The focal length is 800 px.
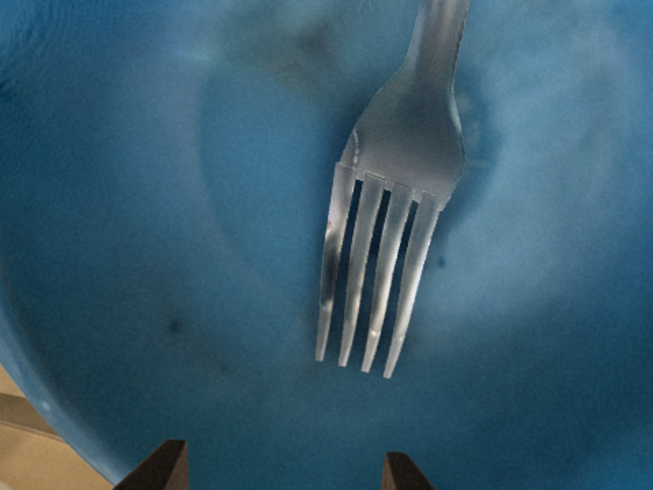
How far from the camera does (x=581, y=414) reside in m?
0.168

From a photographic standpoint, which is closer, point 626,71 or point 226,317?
point 626,71

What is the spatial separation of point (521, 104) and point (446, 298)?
0.152ft

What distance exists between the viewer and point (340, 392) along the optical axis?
0.183 meters

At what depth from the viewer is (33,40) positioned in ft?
0.476

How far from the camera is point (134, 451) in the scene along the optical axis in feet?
0.509

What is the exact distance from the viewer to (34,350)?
0.149 m

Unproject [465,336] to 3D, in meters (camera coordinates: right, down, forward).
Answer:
(0.032, 0.021, 0.183)

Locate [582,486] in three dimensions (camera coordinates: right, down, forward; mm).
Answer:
(51, 48, 161)

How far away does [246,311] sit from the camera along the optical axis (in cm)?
18.3

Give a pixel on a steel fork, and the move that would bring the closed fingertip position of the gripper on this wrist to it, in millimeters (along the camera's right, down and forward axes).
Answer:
[408, 136], offset (23, -56, 47)

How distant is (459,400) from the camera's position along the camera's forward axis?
18.0 cm

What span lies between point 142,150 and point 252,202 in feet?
0.088

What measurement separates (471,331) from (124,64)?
3.78 inches

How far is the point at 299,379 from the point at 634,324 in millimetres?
73

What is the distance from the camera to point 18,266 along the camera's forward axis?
0.148 metres
